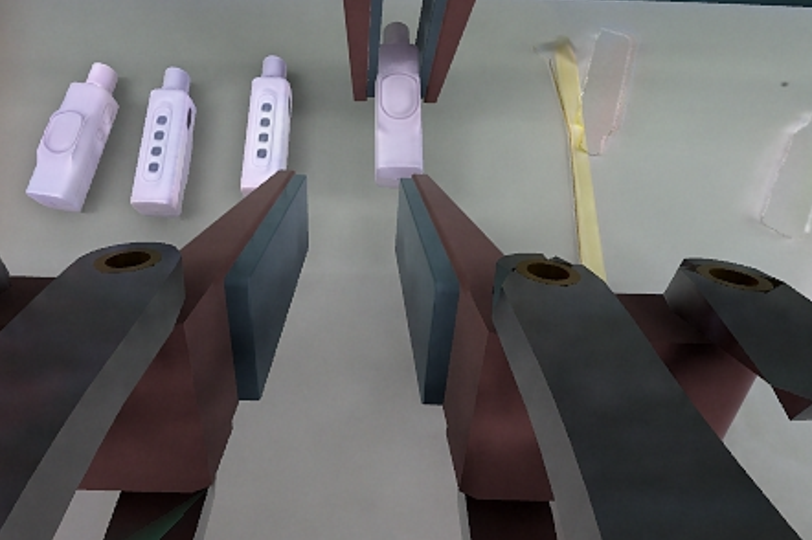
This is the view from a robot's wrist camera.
Using depth, how far is the pale lavender component located at <63, 166> from the yellow tape strip located at <564, 79>? Measure in inches. -> 7.5 inches.
which one closer to camera, the pale lavender component located at <63, 166> or the yellow tape strip located at <564, 79>? -> The pale lavender component.
Report the longest visible dimension of the pale lavender component located at <63, 166>. Measure in inches. -> 2.3 inches.
